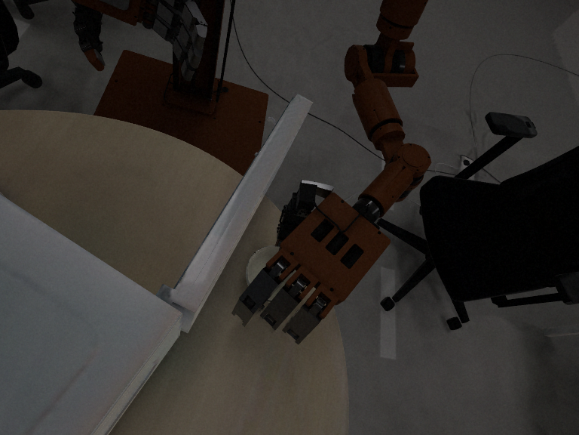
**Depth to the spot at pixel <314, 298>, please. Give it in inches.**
16.7 in

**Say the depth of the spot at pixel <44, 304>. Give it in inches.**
11.8 in

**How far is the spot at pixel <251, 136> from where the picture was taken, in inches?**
51.0 in

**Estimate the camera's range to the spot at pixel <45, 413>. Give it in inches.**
10.7 in

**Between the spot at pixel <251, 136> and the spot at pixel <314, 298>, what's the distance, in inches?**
38.8 in

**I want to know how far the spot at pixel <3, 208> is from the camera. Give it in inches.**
12.6 in

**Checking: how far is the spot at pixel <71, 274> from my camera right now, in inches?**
12.4 in

